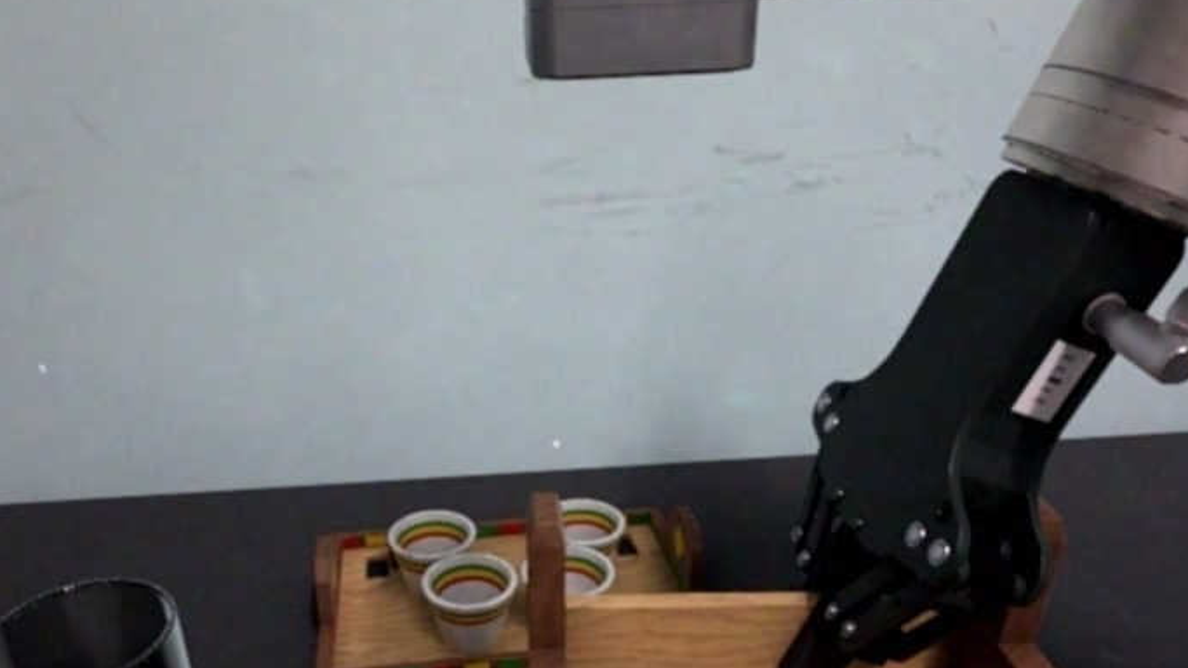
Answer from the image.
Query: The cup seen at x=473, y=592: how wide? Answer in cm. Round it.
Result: 4
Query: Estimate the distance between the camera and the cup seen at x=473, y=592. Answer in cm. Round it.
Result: 39
